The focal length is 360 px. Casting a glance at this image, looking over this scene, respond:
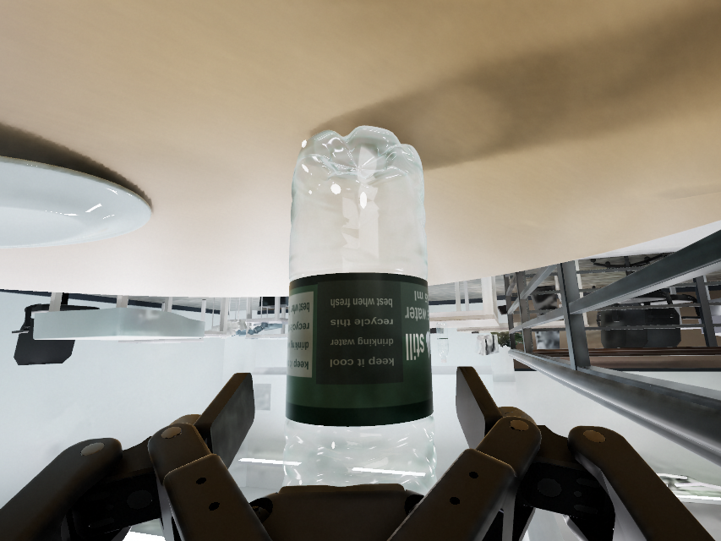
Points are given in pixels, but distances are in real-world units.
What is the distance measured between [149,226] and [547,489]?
301mm

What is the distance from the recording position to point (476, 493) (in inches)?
2.93

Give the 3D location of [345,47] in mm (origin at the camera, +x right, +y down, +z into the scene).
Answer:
(-5, -70, 115)

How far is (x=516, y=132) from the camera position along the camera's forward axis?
0.16 metres

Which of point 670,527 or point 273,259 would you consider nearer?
point 670,527

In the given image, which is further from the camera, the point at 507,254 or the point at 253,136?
the point at 507,254

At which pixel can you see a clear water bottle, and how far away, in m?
[354,262], 0.136 m

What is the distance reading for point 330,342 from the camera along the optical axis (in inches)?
5.20

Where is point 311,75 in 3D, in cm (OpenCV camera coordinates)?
(-1.7, -6.8, 12.7)

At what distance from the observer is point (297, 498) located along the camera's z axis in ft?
0.28

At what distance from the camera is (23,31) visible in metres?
0.11

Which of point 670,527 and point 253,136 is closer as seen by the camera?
point 670,527

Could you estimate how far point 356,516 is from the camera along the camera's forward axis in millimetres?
78

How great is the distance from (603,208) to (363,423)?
9.21 inches

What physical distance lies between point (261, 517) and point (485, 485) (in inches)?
1.93

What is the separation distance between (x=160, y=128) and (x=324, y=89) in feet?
0.25

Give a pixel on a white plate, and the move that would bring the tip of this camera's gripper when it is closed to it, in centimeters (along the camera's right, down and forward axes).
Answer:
(62,215), offset (-16.4, -7.8, 4.8)

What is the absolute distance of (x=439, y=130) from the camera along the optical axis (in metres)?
0.16

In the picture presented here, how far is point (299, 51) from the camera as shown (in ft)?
0.38
